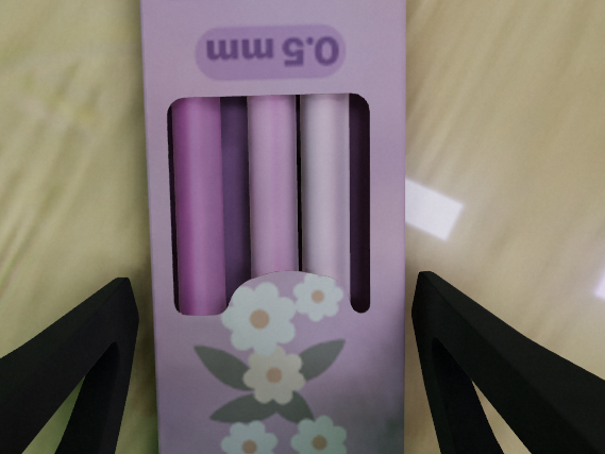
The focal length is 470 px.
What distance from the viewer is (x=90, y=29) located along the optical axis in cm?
11.3

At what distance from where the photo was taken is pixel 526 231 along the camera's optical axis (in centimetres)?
12.5

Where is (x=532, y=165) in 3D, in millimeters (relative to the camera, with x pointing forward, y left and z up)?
(123, -57, 16)

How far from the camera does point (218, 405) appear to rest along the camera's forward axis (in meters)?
0.107

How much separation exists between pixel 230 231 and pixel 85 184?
3.9 cm

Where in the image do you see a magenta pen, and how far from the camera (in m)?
(204, 140), 0.103 m

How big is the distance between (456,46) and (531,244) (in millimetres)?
53

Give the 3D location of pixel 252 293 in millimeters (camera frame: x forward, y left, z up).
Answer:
(105, 11, -15)

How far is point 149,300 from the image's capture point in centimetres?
12.2

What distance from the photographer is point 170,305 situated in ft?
0.342

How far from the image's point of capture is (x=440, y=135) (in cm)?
12.1

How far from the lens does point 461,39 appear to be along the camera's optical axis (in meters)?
0.118

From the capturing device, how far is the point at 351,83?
0.101 metres

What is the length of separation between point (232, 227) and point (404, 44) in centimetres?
5.8

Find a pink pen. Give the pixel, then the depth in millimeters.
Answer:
(273, 172), 104 millimeters

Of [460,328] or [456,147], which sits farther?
[456,147]

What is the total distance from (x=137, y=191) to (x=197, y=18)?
0.046m
